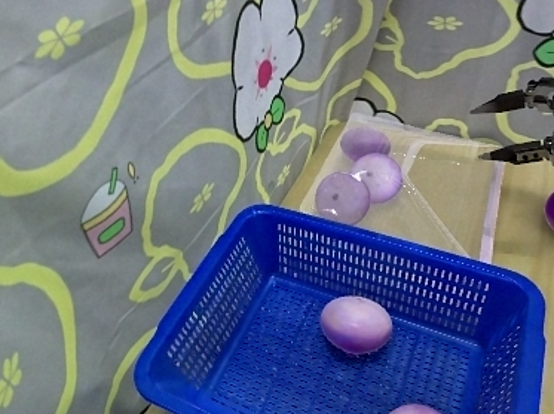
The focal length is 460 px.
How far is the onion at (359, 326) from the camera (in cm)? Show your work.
Physical size ≈ 7.0 cm
Opposite edges: (332, 300), (380, 347)
Apparent size = sqrt((380 - 332)^2 + (347 - 300)^2) = 67 px
Distance = focal length * physical size / apparent size = 460 * 7.0 / 67 = 48.1 cm
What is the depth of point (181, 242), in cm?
53.5
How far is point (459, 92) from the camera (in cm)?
76.1
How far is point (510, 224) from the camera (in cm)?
65.6
